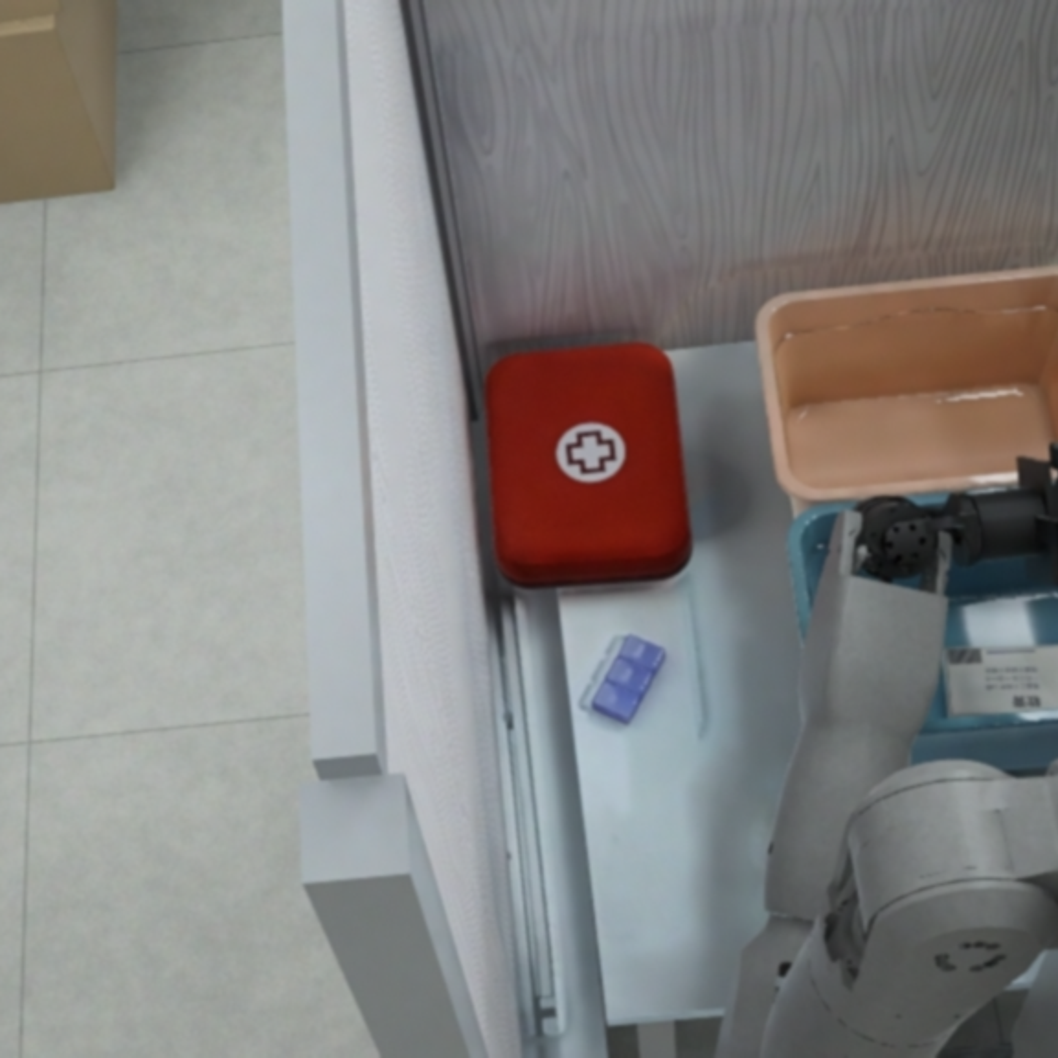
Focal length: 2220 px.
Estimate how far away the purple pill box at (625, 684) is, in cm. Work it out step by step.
Physical size ≈ 8.5 cm
Opposite edges: (608, 717), (649, 641)
Size in pixels = √((649 − 608)² + (717 − 641)²) = 86 px
Distance = focal length × physical size ÷ size in pixels = 2220 × 8.5 ÷ 86 = 219.4 cm
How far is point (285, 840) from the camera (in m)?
2.881
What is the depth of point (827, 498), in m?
2.000
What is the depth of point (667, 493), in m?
2.141
